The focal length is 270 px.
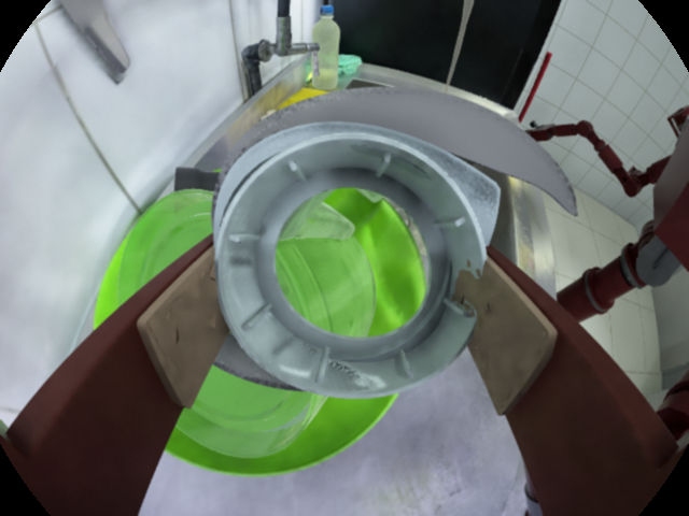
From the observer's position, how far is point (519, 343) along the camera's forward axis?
0.04 metres

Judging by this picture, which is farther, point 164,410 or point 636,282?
point 636,282

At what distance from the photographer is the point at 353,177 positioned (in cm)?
7.3

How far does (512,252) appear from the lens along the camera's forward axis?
1.281 feet

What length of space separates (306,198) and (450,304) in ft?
0.16

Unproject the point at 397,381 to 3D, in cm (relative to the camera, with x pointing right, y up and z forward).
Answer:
(1.4, -3.2, 6.3)

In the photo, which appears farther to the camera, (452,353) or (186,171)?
(186,171)

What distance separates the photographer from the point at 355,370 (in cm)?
7.2

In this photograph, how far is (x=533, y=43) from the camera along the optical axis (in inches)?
16.32

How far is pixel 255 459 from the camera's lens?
0.15 m

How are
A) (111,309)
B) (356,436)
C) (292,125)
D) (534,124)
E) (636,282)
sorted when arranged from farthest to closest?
(534,124) → (636,282) → (111,309) → (356,436) → (292,125)

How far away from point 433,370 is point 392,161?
5.1 cm

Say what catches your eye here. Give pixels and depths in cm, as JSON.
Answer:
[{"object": "long thin red bar", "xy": [525, 109], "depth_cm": 92.4}, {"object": "long thin beige strip", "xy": [468, 3], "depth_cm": 23.6}, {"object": "tap pipe", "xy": [249, 59], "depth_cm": 37.0}, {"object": "grey food processor blade", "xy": [412, 170], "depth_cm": 5.9}, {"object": "grey metallic utensil", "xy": [116, 59], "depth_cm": 15.2}]

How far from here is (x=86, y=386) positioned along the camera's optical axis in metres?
0.02

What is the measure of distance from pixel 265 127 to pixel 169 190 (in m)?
0.33

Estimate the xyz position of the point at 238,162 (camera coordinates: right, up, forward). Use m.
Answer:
(-0.024, 0.021, 0.055)

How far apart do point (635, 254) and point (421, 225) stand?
0.78 metres

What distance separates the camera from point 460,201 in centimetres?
5.4
